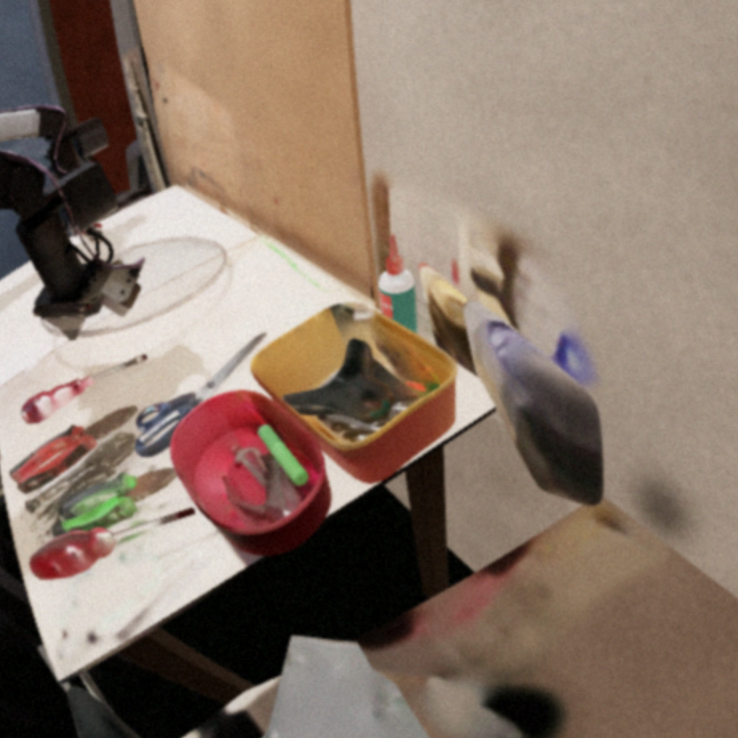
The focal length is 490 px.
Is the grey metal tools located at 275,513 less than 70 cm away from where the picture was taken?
Yes.

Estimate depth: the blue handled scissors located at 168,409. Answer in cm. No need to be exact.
56 cm.

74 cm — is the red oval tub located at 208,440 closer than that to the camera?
Yes.

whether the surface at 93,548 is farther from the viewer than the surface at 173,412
No.

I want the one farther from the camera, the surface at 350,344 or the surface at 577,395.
The surface at 350,344.

